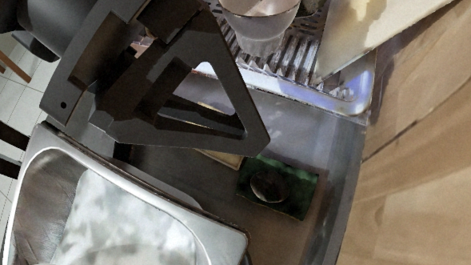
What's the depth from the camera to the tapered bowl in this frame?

Approx. 34.6 cm

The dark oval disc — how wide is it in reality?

Approx. 4.6 cm

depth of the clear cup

Approx. 35.9 cm

